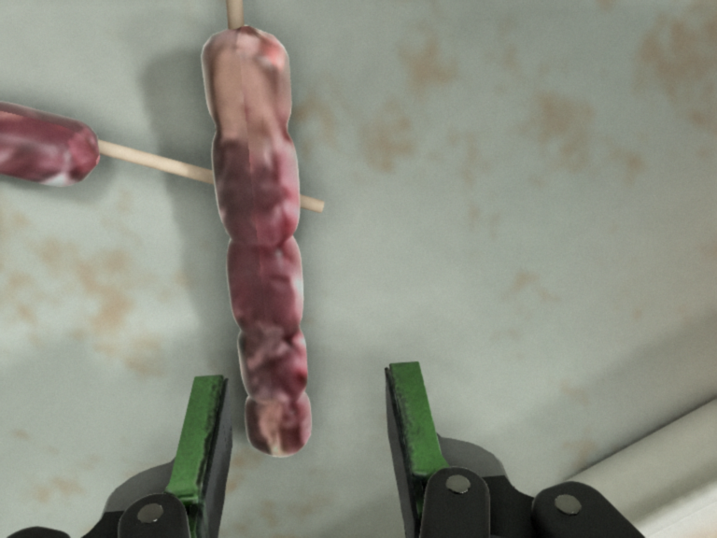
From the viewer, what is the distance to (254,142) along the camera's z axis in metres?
0.165

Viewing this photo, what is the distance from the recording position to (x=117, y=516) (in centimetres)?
11.8

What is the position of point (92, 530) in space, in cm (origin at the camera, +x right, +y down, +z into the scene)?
(-5.0, 4.9, 11.6)

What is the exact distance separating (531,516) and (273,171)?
0.107 m

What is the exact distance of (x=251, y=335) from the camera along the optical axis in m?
0.198

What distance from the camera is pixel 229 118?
16.1 cm

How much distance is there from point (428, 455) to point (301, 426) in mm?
102

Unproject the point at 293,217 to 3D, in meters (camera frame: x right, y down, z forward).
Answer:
(-0.019, -0.015, 0.181)

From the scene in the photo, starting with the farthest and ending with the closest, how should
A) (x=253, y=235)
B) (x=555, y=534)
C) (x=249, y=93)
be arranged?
(x=253, y=235)
(x=249, y=93)
(x=555, y=534)

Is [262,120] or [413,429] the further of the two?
[262,120]

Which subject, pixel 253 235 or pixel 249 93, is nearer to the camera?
pixel 249 93

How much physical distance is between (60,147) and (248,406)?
0.104 metres

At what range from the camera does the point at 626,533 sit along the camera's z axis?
10.4 centimetres

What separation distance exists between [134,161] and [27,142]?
28mm

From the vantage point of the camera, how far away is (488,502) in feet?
0.371

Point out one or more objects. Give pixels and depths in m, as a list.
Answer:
- meat skewer [257, 169]: 0.168 m

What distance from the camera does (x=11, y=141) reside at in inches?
6.54

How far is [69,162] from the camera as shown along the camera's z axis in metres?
0.170
